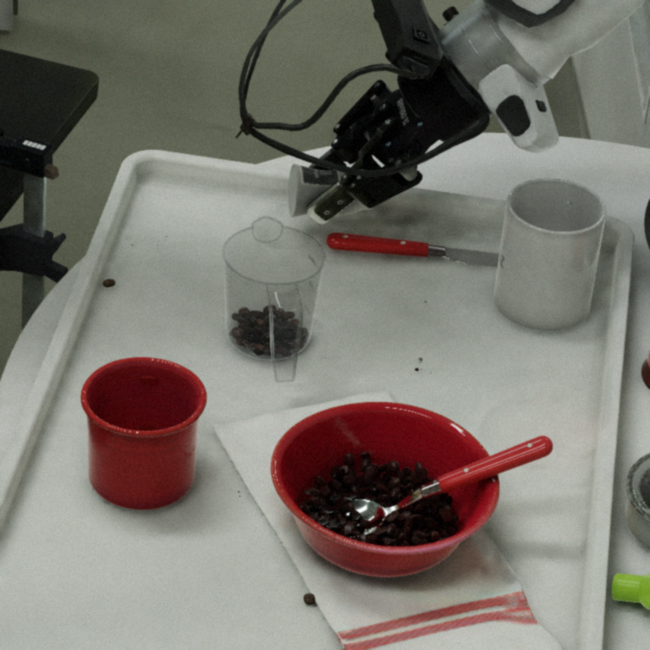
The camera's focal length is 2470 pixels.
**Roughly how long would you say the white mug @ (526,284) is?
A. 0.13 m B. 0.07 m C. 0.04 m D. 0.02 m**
A

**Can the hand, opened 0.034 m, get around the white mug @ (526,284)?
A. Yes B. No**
B

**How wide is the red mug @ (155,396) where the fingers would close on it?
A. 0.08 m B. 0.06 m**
A

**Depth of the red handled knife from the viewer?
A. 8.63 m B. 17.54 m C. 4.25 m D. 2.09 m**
D

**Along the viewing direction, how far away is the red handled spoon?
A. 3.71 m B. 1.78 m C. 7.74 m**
B

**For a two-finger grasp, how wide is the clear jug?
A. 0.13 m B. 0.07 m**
B

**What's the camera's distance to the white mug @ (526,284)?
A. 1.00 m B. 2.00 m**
B

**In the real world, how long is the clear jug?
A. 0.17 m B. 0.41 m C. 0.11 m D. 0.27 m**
C

